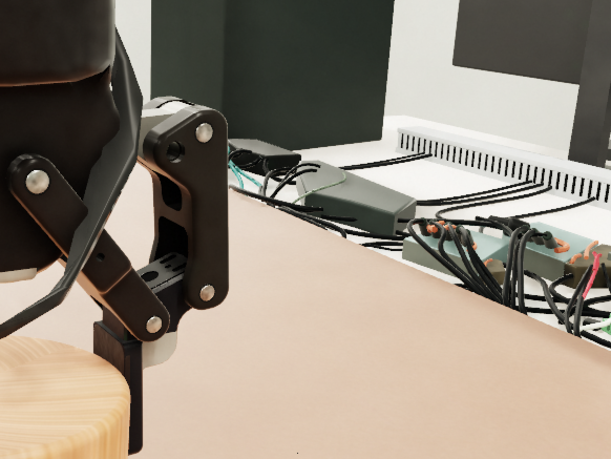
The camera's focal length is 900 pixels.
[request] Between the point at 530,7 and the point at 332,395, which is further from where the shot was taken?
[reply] the point at 530,7
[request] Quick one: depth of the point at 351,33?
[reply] 144.4 centimetres
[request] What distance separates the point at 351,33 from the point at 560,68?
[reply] 32.2 centimetres
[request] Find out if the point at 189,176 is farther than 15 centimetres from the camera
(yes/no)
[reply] yes
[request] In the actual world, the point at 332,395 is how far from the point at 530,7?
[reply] 99.1 centimetres
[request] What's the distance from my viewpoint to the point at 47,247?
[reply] 23.1 centimetres
